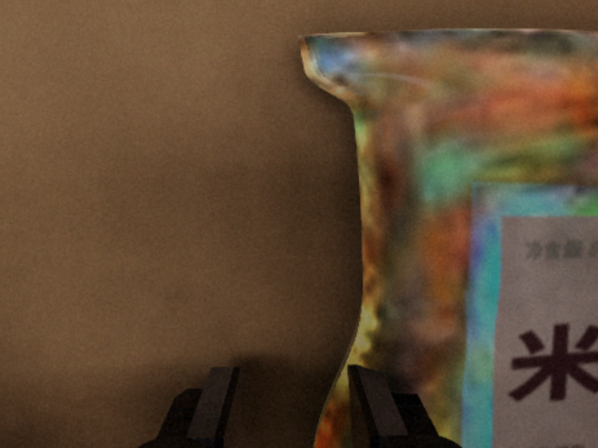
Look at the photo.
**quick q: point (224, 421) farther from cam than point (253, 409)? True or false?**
False

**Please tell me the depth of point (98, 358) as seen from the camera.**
159 mm

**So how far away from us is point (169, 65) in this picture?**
151 mm

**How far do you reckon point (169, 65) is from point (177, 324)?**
60 mm

